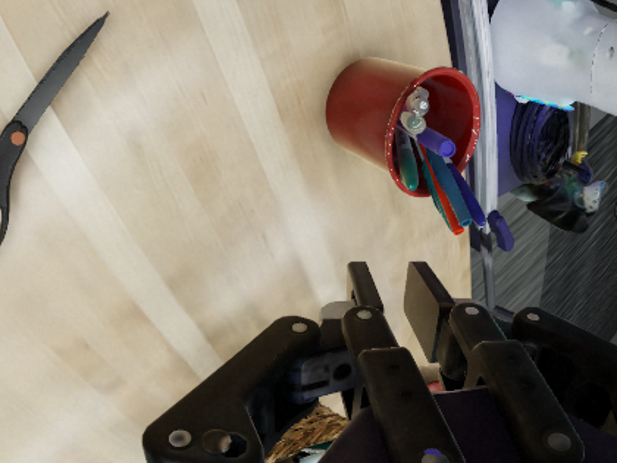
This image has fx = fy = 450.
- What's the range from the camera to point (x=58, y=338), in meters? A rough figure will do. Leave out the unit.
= 0.29
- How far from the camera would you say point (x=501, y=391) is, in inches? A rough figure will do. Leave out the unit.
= 3
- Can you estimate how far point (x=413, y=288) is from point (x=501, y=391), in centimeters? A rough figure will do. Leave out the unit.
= 8
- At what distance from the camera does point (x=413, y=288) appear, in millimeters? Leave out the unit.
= 158
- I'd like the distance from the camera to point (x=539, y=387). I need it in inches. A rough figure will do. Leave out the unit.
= 3
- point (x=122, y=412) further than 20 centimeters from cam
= Yes.
